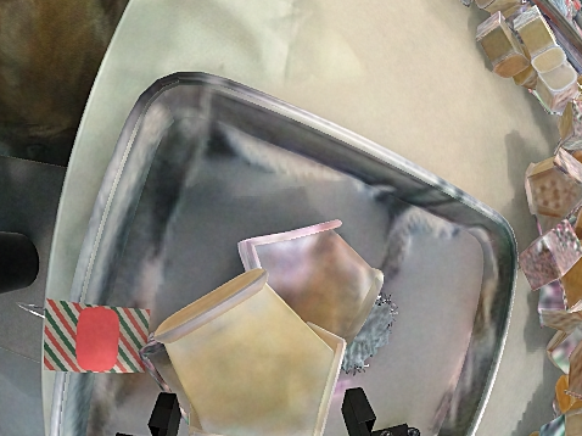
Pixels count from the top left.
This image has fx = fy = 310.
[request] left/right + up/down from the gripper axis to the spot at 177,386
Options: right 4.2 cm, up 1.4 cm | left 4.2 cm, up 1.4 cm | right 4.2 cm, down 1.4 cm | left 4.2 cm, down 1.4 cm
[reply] left 4.2 cm, down 1.4 cm
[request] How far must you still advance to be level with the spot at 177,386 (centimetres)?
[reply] 2.4 cm
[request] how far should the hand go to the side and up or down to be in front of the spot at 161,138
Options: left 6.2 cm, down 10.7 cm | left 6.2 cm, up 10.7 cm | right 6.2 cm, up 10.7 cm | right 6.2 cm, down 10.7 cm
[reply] left 6.2 cm, up 10.7 cm
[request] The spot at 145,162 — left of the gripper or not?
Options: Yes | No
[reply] Yes
